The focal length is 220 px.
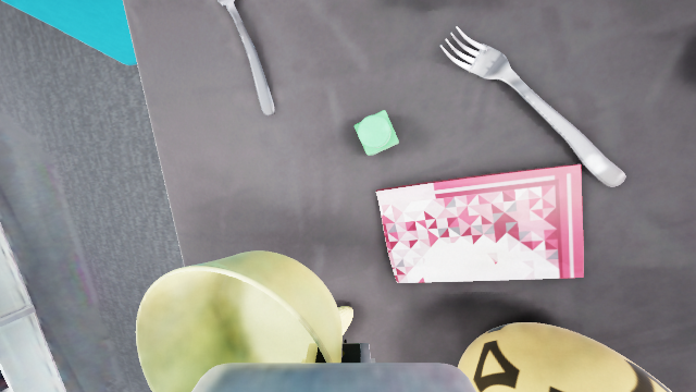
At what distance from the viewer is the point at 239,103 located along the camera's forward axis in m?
0.254

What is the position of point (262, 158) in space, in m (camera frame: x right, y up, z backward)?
(-0.102, 0.045, -0.261)

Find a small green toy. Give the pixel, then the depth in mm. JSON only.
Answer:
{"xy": [383, 135], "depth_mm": 179}

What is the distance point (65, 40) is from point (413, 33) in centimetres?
162.8

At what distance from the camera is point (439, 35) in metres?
0.198

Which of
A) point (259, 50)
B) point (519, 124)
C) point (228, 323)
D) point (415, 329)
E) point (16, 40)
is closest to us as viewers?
point (228, 323)

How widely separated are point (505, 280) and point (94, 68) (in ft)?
5.353

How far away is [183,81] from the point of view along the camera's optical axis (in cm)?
26.4

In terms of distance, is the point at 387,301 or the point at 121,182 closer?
the point at 387,301

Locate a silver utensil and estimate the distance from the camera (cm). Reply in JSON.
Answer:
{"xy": [255, 65], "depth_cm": 23.4}

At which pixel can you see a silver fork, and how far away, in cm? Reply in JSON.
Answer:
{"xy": [485, 68], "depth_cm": 19.3}

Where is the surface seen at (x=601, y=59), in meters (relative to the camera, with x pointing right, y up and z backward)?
(0.205, 0.110, -0.177)

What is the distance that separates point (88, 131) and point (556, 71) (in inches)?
66.21

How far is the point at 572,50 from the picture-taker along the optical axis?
0.180 meters

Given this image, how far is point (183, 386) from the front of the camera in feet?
0.439

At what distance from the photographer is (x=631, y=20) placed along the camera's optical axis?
169 mm

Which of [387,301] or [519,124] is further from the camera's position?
[387,301]

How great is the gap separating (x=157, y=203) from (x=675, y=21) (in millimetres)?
1467

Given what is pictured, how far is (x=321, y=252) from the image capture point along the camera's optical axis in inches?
10.57

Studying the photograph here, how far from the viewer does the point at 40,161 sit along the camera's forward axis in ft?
3.844
